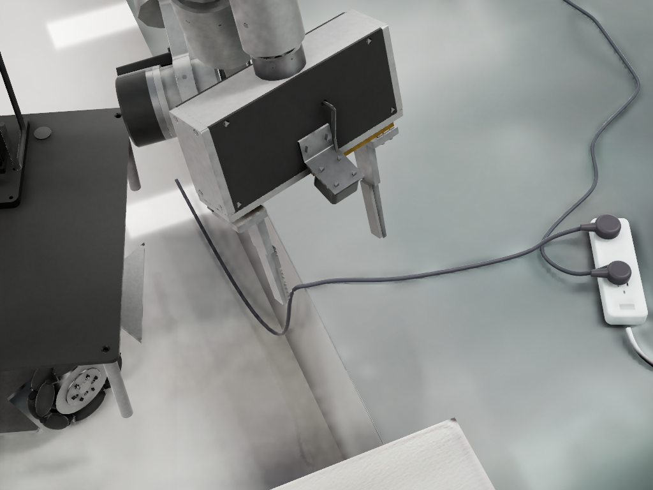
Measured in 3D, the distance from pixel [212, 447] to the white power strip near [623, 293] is 0.71 m.
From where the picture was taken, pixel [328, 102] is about 0.75 m away.
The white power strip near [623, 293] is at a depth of 1.56 m.
